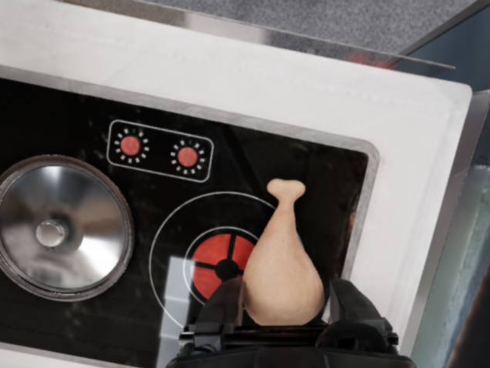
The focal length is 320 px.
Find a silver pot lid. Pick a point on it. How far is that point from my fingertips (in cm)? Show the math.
Where the fingertips would meet: at (286, 296), depth ≈ 19.5 cm
Silver pot lid: at (58, 229), depth ≈ 20.4 cm
Forward = object depth - fingertip depth = 20.4 - 19.5 = 0.9 cm
Right of the fingertips ≈ -14.3 cm
Down from the fingertips ≈ -3.9 cm
Distance = √(forward² + right² + down²) = √(0.9² + (-14.3)² + (-3.9)²) = 14.8 cm
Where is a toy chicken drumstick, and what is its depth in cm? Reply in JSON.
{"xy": [267, 275], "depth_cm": 18.1}
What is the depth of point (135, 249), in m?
0.22
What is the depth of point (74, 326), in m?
0.23
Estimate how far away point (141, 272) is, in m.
0.22
